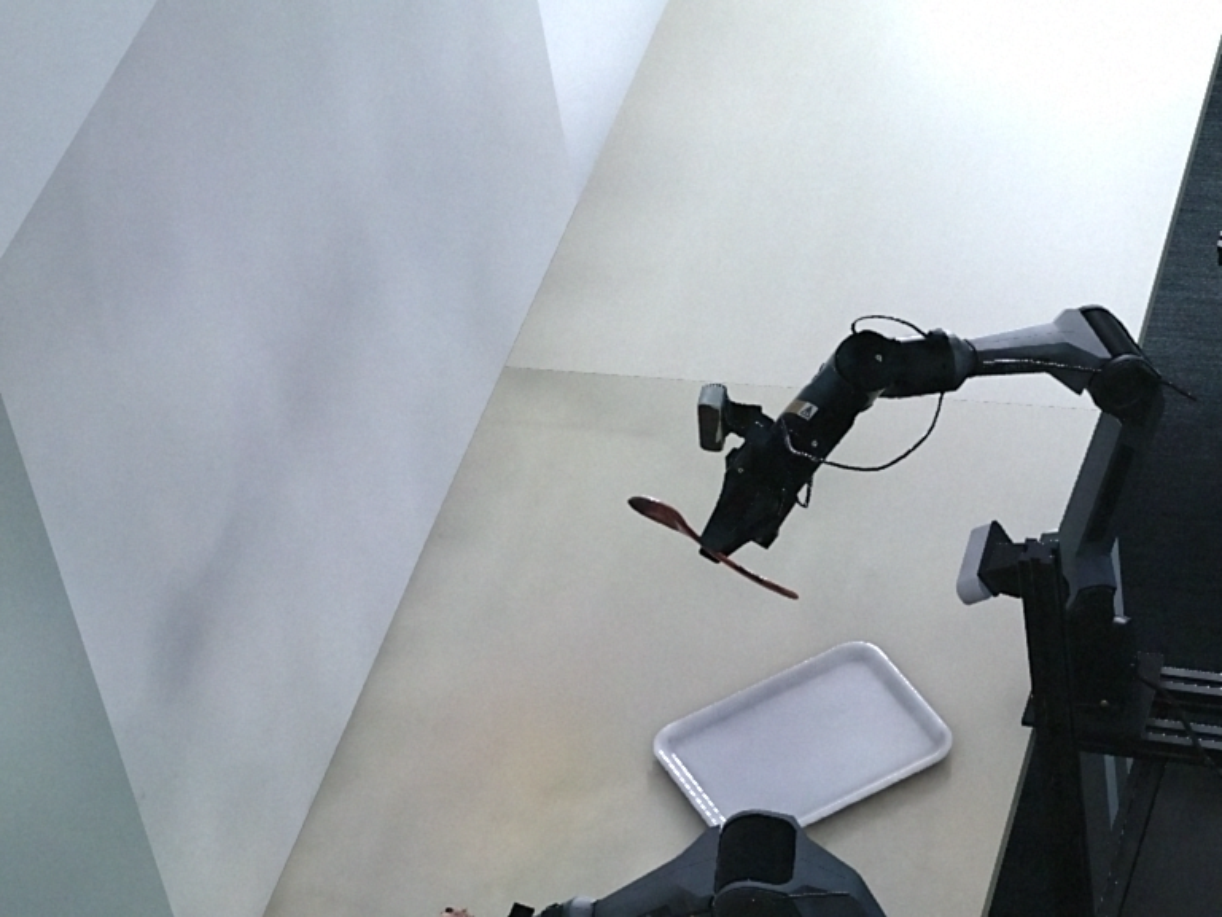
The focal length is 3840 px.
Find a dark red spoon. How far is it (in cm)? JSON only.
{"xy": [675, 518], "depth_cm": 337.9}
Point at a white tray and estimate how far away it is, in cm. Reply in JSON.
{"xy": [832, 725], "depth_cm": 387.3}
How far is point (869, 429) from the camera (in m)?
4.21
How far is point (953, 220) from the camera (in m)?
4.46
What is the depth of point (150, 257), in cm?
343.0
